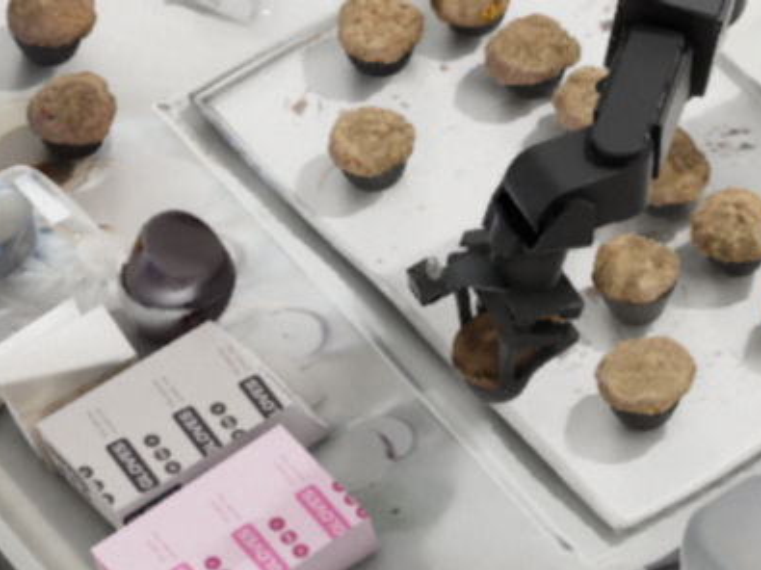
| the golden muffin at [652, 268] depth from viewpoint | 4.43 m |
| camera-to-small white box at [52, 357] distance | 4.34 m |
| true width of the brown muffin at [640, 368] | 0.07 m |
